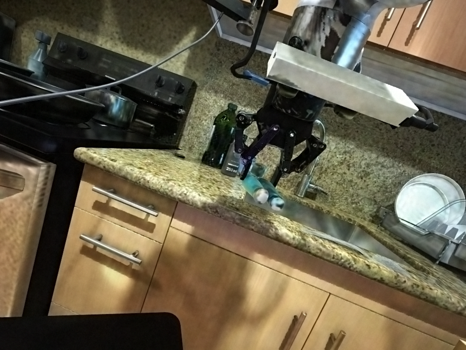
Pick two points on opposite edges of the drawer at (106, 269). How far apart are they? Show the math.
True size ≈ 25.5 cm
Opposite edges: (62, 255), (150, 284)
Size in the image = sqrt((150 - 62)^2 + (284 - 255)^2) = 93 px
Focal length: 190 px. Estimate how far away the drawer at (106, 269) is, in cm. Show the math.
Depth = focal length * true size / size in the image = 190 * 25.5 / 93 = 52.1 cm
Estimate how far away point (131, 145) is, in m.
0.650
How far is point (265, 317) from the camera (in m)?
0.463
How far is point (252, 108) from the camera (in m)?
0.966
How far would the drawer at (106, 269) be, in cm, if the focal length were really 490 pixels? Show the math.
Depth = focal length * true size / size in the image = 490 * 25.5 / 93 = 134.4 cm
